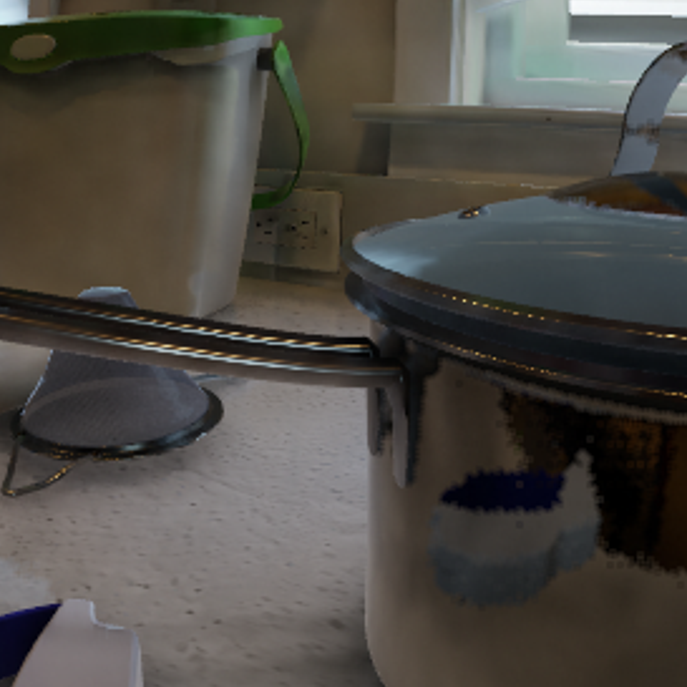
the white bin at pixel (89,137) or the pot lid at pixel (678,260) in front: The pot lid
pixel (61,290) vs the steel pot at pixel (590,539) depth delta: 16.8 inches
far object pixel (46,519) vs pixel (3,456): Pixel (3,456)
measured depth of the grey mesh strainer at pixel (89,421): 12.0 inches
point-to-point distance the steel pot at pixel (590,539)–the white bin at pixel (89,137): 18.2 inches
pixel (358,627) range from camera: 8.7 inches
